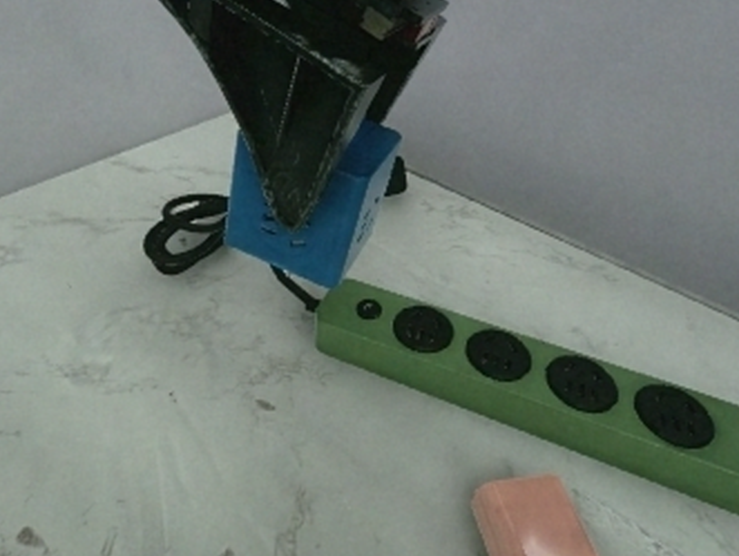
Query: Report the depth value at the blue cube socket near (246, 222). Measure in inches. Format: JSON
Result: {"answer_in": 9.0}
Query: Determine whether the pink plug near (536, 528) is positioned farther from the camera than the spot at pixel (27, 273). Format: JSON
Result: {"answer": false}
Query: Which is closer to where the photo was taken from, the spot at pixel (202, 237) or the spot at pixel (141, 483)? Format: JSON
Result: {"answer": "spot at pixel (141, 483)"}
